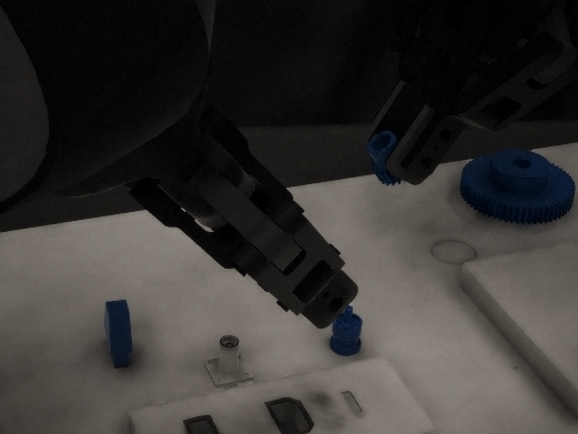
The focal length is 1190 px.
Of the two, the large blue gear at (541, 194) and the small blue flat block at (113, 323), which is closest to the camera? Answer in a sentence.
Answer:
In this photo, of the large blue gear at (541, 194) and the small blue flat block at (113, 323), the one closer to the camera is the small blue flat block.
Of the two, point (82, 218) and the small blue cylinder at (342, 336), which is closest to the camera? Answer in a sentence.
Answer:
In this photo, of point (82, 218) and the small blue cylinder at (342, 336), the one closer to the camera is the small blue cylinder at (342, 336).
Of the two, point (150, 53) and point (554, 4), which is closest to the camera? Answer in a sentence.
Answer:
In this photo, of point (150, 53) and point (554, 4), the one closer to the camera is point (150, 53).
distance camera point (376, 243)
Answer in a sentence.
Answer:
Point (376, 243) appears at a camera distance of 616 millimeters.
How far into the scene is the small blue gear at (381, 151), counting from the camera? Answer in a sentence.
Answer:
The small blue gear at (381, 151) is at a depth of 585 millimeters.
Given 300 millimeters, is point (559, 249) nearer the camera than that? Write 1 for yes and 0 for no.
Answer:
0
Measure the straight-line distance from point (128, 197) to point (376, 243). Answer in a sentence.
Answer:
In the real scene, point (128, 197) and point (376, 243) are separated by 142 millimeters, point to point.
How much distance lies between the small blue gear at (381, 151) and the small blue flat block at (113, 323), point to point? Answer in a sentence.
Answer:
In the real scene, the small blue gear at (381, 151) and the small blue flat block at (113, 323) are separated by 162 millimeters, point to point.
